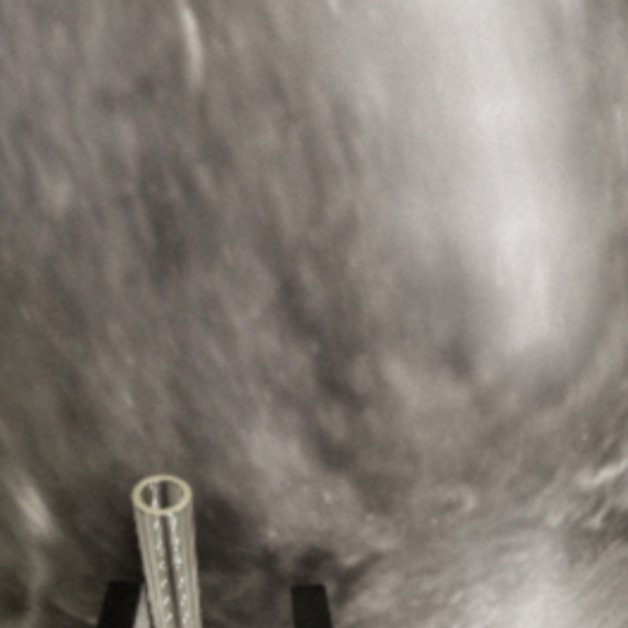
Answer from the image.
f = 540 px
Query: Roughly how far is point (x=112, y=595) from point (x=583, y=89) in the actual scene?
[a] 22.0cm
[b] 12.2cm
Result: b
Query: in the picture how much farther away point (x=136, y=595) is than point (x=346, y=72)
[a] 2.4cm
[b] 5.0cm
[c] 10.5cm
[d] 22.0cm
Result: a
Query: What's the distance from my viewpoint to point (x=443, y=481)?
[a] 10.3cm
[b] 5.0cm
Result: a
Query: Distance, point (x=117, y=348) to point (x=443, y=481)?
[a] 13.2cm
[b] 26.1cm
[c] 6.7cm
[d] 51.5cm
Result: c
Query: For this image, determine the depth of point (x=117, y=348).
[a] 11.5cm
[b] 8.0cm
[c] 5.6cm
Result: b
